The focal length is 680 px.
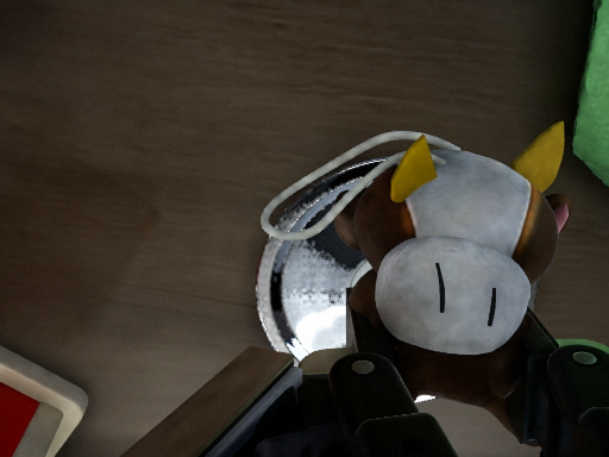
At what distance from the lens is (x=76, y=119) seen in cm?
21.3

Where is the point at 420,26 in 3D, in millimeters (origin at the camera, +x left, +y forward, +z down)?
(-34, 203, -60)

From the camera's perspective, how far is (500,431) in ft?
0.875

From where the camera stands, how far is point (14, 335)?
9.67 inches

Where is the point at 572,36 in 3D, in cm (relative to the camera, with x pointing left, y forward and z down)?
(-8.0, 20.5, -5.7)

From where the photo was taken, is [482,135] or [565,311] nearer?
[482,135]

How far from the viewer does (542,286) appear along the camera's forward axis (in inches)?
9.45

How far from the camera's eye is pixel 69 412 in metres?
0.248

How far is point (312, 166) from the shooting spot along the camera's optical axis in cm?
22.1

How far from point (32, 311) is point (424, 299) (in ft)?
0.544

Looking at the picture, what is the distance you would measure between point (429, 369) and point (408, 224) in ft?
0.107

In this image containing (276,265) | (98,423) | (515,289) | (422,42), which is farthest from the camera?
(98,423)

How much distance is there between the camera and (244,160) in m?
0.219

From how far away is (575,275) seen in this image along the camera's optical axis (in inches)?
9.39

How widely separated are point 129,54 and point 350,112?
2.73 inches

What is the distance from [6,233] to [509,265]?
0.171m

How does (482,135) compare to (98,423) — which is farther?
(98,423)
